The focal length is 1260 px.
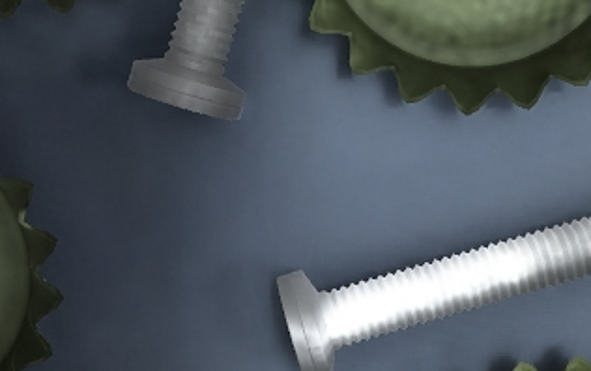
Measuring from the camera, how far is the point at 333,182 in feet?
0.350

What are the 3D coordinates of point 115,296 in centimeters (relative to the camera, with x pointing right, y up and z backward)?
(-1.6, -1.0, -10.8)

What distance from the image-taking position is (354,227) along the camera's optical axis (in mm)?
107

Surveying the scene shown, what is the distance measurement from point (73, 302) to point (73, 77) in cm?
1.9

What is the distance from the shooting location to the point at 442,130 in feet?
0.348

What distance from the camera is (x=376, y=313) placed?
102 millimetres

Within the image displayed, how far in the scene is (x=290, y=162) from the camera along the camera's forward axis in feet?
0.349

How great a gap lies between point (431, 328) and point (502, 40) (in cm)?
2.6

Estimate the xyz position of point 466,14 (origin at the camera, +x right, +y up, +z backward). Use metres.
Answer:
(0.014, 0.014, -0.103)

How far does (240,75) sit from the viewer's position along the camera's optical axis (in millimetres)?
105

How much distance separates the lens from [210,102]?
3.80 inches

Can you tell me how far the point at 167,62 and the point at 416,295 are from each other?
27 mm

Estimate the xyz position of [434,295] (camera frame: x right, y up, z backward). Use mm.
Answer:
(11, -9, -102)

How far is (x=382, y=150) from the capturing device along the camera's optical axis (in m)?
0.106

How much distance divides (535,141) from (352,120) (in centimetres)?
1.6

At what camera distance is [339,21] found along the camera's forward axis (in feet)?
0.327
